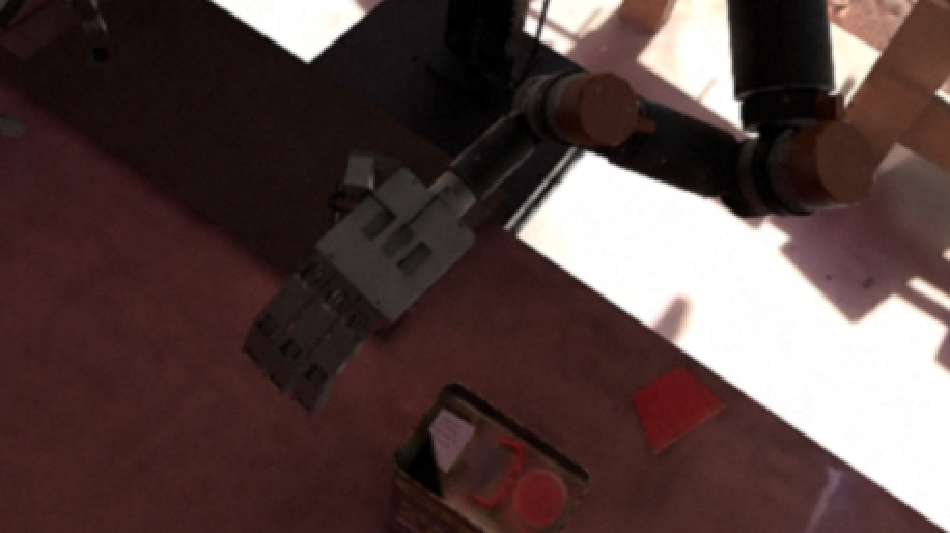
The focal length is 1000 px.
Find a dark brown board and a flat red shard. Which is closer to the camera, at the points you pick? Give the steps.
Dark brown board: pixel (63, 19), depth ≈ 136.6 cm
Flat red shard: pixel (681, 405), depth ≈ 122.8 cm
Comparison: 122.8 < 136.6
Closer to the camera: flat red shard
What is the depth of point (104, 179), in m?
1.260
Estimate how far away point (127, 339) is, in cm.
114.9
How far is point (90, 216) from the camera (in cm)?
122.7
